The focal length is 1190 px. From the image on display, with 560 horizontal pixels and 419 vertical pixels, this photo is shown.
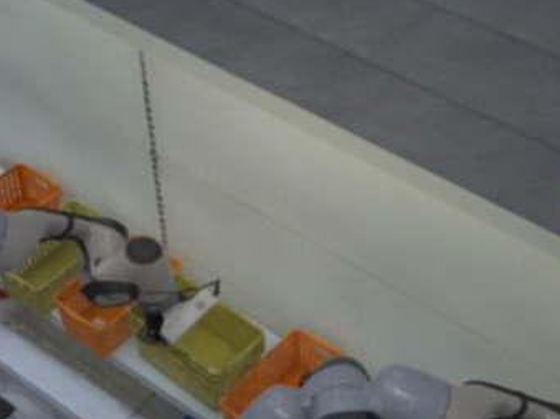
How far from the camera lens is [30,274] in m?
2.935

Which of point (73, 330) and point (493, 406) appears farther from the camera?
point (73, 330)

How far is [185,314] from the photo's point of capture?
239.8 cm

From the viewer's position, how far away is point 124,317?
8.912 ft

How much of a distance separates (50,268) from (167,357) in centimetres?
48.8

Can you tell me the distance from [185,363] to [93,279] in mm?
408

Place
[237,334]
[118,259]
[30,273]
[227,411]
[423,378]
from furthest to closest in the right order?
1. [30,273]
2. [237,334]
3. [227,411]
4. [118,259]
5. [423,378]

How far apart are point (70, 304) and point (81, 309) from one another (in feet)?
0.166

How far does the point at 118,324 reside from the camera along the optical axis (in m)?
2.707

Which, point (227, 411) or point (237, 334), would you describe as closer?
point (227, 411)

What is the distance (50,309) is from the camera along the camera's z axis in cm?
283.5

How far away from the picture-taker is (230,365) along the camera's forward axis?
2537mm

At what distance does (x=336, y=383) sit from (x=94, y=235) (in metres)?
0.638

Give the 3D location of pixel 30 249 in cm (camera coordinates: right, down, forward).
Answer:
(-45.8, 7.4, 219.0)

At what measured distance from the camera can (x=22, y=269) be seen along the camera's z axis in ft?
9.565

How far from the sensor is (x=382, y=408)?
6.339 feet

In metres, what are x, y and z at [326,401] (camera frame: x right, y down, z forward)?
(0.075, 0.314, 1.944)
